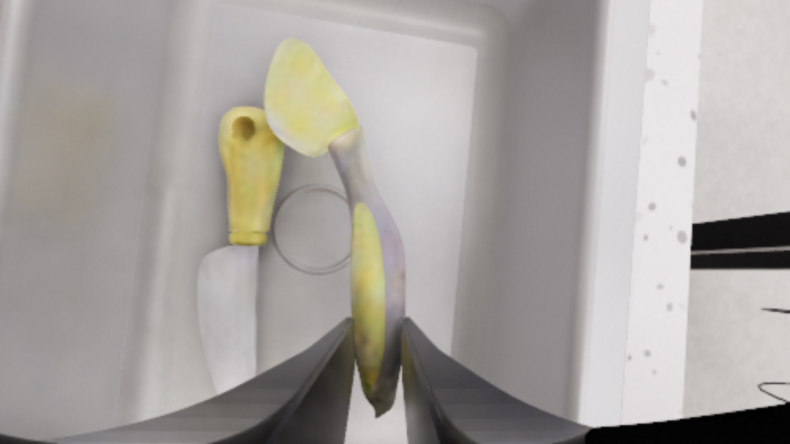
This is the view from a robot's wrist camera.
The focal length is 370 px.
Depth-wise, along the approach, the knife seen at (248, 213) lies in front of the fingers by 5.0cm.
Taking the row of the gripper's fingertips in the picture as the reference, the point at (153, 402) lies below it.
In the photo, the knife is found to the left of the gripper.
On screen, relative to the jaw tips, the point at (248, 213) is higher.
